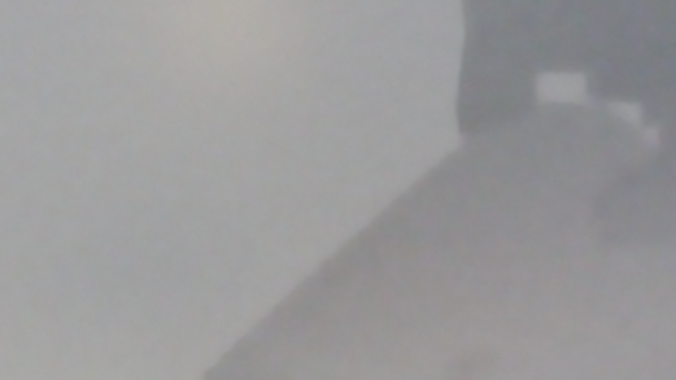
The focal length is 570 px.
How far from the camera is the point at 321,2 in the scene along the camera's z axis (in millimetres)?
194

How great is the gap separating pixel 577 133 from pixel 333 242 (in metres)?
0.107

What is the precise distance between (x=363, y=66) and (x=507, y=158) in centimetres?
6.4

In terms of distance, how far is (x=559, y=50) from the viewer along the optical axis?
0.189 metres

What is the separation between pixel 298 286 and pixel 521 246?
99 mm

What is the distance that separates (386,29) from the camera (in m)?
0.195

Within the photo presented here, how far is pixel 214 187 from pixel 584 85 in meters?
0.146

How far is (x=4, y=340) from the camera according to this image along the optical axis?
0.965 feet

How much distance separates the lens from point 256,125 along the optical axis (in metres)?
0.220

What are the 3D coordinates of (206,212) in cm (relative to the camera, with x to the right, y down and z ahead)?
(-5.0, 1.0, 24.2)

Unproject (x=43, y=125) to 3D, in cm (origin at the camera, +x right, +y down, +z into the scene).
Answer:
(-10.5, -2.2, 23.2)

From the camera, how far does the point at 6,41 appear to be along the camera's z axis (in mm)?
217

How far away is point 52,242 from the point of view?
260 millimetres

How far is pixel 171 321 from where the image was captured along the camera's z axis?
10.84 inches

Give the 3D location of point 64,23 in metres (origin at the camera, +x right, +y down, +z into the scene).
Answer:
(-0.088, -0.054, 0.211)

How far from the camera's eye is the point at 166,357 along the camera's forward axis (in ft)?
0.946

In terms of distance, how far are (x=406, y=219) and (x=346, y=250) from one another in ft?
0.098
